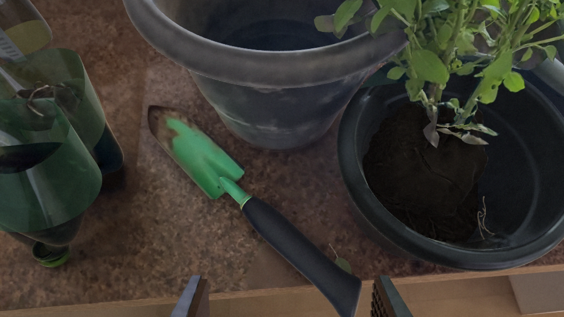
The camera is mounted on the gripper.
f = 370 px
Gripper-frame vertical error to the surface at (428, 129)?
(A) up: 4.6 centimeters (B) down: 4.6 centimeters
(A)

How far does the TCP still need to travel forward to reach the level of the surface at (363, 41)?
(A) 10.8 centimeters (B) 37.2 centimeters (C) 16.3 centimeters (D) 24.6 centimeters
(A)

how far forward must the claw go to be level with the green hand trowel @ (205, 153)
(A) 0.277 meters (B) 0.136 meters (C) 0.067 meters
(A)

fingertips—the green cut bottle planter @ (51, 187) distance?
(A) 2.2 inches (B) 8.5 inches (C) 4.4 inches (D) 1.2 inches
(B)

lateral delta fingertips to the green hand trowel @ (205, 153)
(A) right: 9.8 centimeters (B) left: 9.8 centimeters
(B)

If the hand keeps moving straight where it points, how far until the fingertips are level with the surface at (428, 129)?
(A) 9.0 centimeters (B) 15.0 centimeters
(B)

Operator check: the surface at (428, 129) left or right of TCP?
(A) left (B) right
(B)

